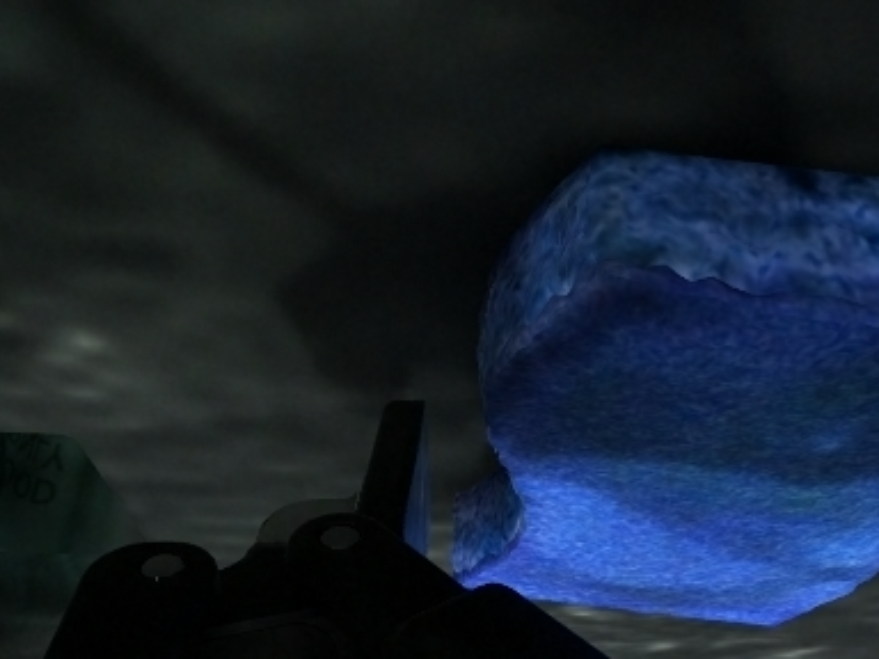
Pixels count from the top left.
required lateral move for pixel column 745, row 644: right
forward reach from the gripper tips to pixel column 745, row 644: 8.8 cm
